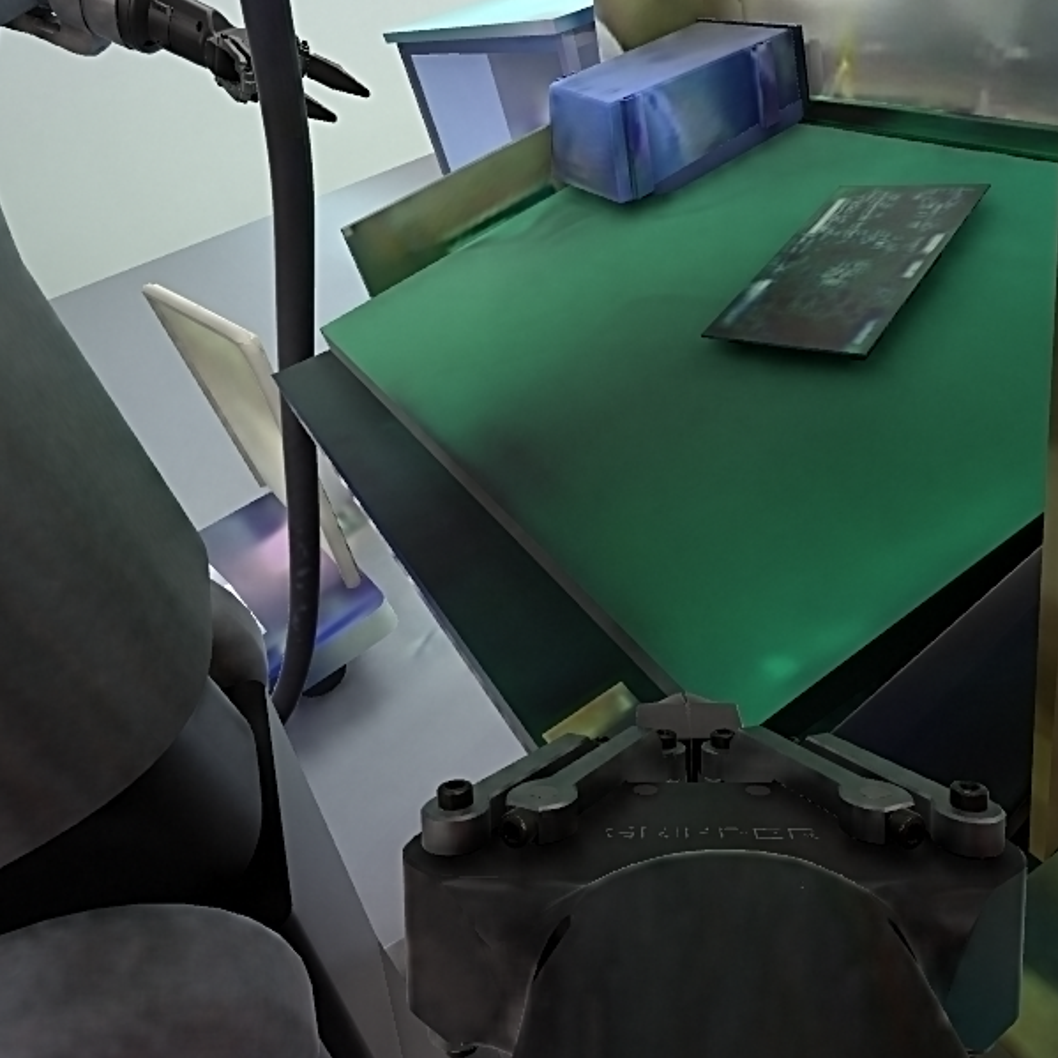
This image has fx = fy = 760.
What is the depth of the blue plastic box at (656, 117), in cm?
62.8
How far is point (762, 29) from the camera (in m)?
0.631
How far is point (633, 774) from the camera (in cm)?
14.0
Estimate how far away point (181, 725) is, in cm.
24.2
